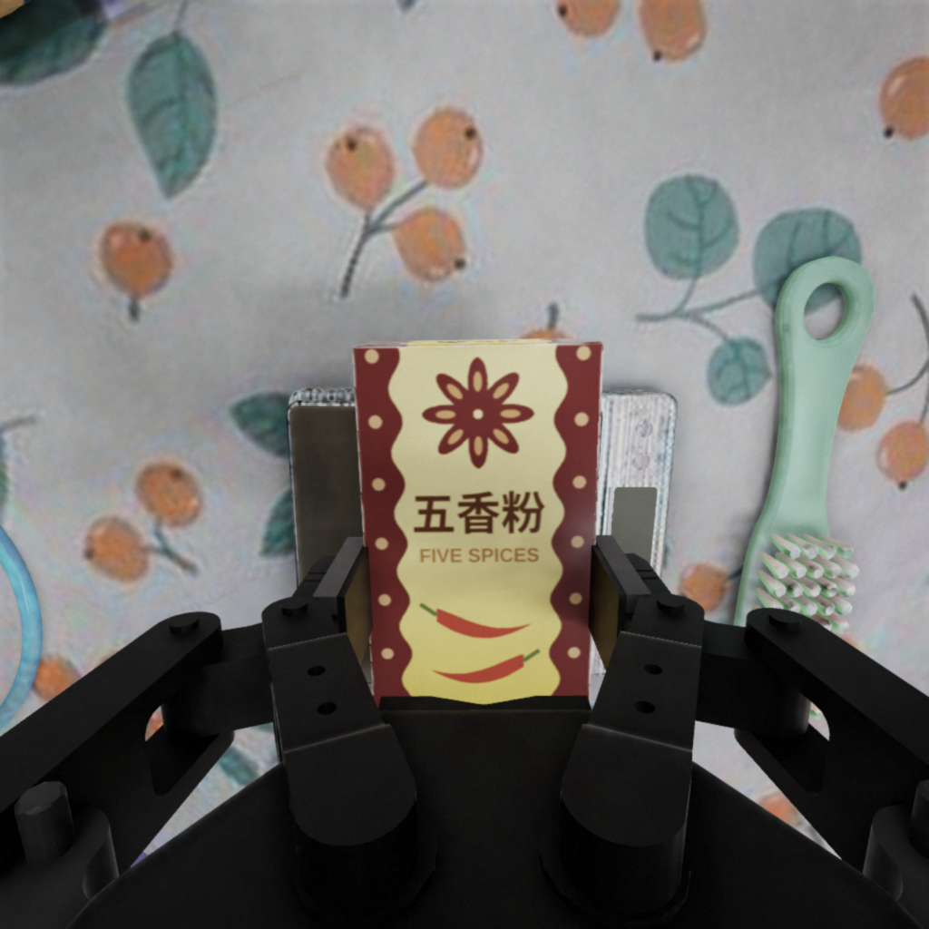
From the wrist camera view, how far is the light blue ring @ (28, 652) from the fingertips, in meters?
0.176 meters.

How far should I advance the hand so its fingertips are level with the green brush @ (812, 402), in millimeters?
55 millimeters.

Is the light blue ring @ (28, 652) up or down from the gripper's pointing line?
Down.

